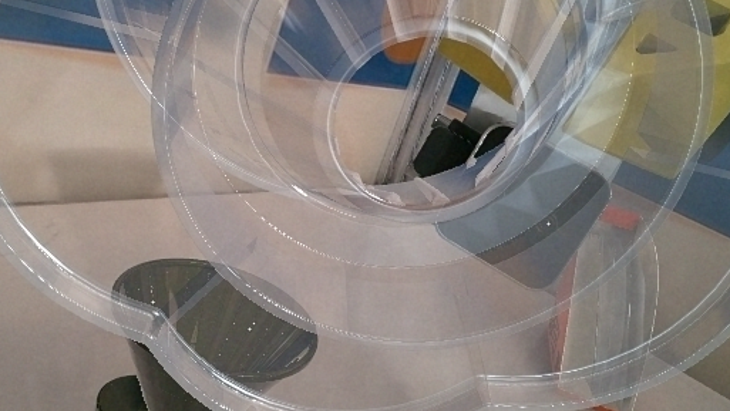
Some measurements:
How far is the surface at (x=2, y=259) from where the picture was taken? Report lengths in centimeters. A rough figure will do. Leave out the unit.
=> 50
How far is the surface at (x=470, y=128) from where the picture was taken? Report lengths in centimeters. A rough figure will do. Leave out the unit.
=> 25
How far is the surface at (x=411, y=86) from where the picture was taken? Report lengths in centimeters. A rough figure will do. Leave out the unit.
=> 94
